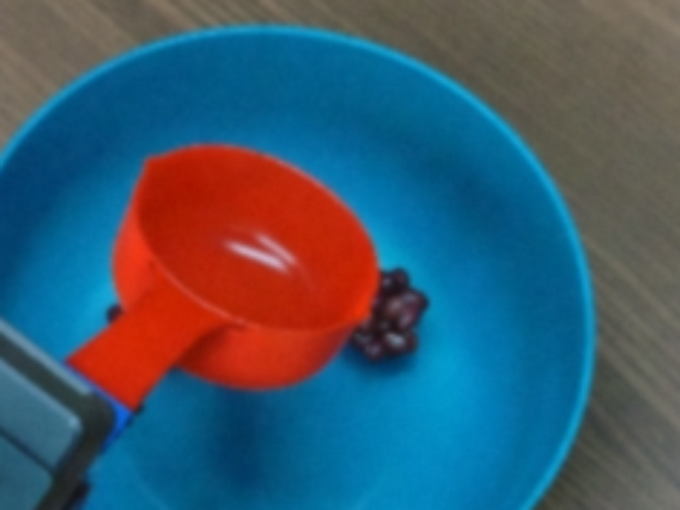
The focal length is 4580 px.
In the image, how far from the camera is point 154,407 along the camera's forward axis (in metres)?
1.24

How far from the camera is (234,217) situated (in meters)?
1.16

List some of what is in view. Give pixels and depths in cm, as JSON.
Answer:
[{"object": "red scoop", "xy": [200, 269], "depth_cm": 115.2}]

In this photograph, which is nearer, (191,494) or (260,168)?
(260,168)

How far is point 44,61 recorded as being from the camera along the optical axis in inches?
52.24

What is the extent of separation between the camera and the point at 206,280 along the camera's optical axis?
1.15m

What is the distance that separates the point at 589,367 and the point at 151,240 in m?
0.12

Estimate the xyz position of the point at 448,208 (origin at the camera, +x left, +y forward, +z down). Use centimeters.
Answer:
(-2.9, 124.9, -1.3)

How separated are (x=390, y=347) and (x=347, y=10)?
145mm

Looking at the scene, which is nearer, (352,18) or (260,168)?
(260,168)

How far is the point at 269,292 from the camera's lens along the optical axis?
3.790ft

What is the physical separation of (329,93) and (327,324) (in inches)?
4.24

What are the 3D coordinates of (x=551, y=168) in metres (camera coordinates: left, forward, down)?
(-0.061, 1.327, -0.025)

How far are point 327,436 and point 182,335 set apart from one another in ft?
0.52

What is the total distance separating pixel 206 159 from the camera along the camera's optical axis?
1144 millimetres

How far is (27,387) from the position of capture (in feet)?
3.03

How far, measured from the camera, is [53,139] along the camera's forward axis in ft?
3.98
